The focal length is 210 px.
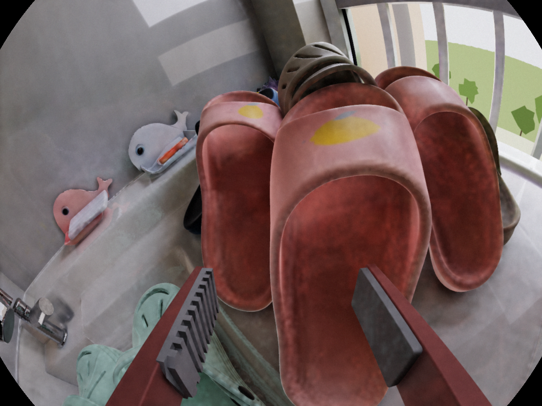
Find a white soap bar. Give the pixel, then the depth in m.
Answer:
[76, 223], 0.291 m

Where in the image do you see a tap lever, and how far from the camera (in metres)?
[51, 305], 0.197 metres

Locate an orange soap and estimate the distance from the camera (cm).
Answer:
[172, 150], 36.5 cm

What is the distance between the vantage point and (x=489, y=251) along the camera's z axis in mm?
110

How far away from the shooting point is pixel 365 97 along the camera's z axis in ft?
0.535

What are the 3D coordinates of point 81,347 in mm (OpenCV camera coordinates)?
(-338, 258, 211)

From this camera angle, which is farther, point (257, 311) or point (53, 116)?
point (53, 116)

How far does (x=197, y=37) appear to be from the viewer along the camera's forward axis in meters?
0.353

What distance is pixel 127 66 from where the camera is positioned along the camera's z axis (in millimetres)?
295

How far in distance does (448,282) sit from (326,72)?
0.646ft

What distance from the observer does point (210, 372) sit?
10.7 centimetres

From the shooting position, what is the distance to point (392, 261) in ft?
0.378

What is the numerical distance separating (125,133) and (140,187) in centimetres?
12.2

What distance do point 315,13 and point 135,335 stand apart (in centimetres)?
66.5

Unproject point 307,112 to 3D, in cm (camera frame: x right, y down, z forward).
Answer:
(3.0, -7.5, 16.5)

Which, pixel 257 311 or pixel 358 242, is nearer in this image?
pixel 358 242

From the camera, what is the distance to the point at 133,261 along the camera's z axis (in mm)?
290

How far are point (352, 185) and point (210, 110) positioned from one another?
0.528ft

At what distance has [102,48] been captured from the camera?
0.242 meters

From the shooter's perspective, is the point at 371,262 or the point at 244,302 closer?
the point at 371,262
